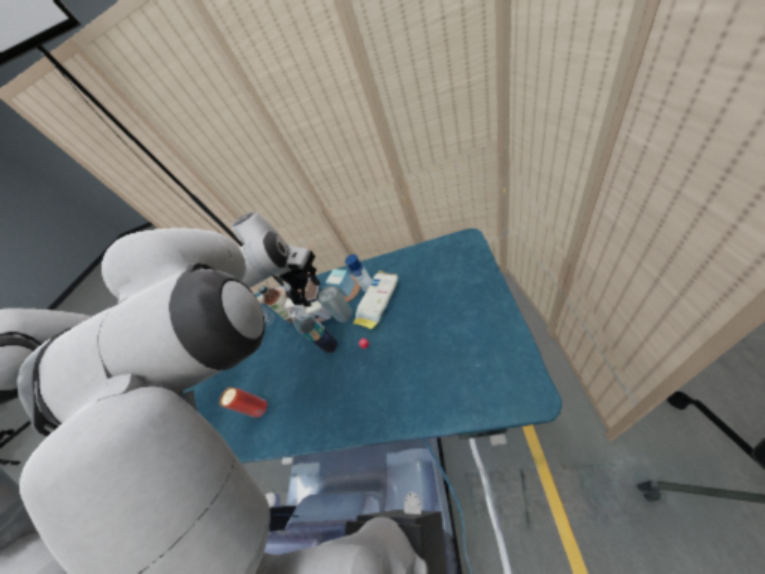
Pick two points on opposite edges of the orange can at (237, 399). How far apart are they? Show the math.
Real size: about 14.3 cm
Edges: (221, 394), (265, 409)
Apparent size = sqrt((265 - 221)^2 + (409 - 394)^2) = 46 px
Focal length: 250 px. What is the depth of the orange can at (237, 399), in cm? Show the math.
Depth = focal length * real size / apparent size = 250 * 14.3 / 46 = 77.7 cm
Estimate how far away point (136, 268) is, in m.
0.273
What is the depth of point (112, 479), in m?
0.171
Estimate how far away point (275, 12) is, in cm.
85.4
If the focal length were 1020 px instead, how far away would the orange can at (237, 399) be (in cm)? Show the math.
Depth = focal length * real size / apparent size = 1020 * 14.3 / 46 = 317.1 cm
